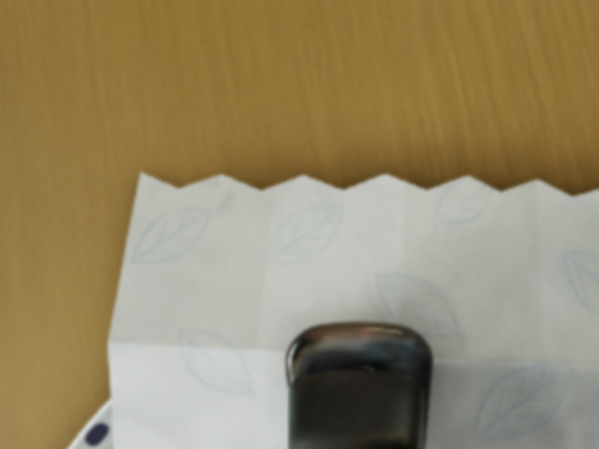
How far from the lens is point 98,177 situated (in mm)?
215

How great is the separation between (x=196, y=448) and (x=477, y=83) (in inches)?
6.79

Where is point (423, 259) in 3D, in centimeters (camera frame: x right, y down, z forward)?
(4.4, 1.3, 16.7)

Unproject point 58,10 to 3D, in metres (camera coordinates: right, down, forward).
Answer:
(-0.096, -0.086, 0.236)

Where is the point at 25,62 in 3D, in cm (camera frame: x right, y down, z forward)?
(-10.9, -6.4, 23.3)

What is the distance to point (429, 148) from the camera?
0.19 metres

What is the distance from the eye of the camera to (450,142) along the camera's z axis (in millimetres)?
192

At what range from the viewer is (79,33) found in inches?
9.12

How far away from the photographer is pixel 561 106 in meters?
0.19

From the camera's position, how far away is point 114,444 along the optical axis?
172mm

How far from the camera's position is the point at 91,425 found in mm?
173

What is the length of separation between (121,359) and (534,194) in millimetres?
156

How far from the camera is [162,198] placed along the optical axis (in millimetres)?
194

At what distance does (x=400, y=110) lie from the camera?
0.20 m
